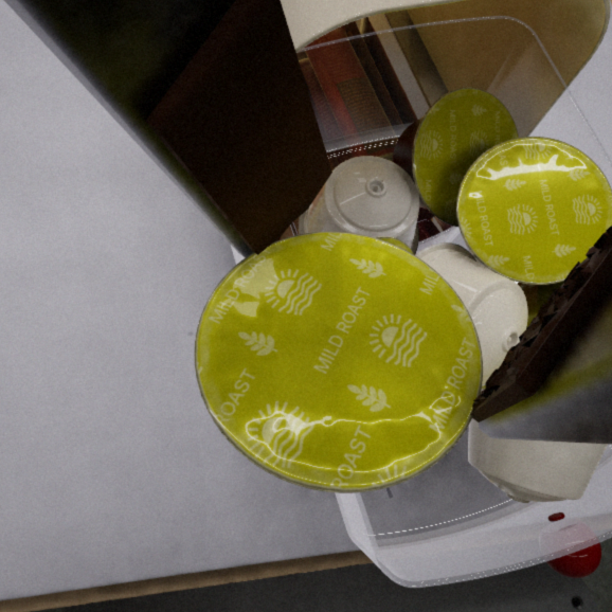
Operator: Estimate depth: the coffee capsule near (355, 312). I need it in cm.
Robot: 9.7 centimeters.
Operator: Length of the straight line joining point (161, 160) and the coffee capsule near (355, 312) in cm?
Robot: 4.4 centimeters.
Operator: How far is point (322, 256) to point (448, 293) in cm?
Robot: 2.6 centimeters.
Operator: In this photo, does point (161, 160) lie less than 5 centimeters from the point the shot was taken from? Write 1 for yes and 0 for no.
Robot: 0
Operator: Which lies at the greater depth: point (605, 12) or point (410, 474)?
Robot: Point (605, 12).
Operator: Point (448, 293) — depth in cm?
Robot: 10.2 centimeters.
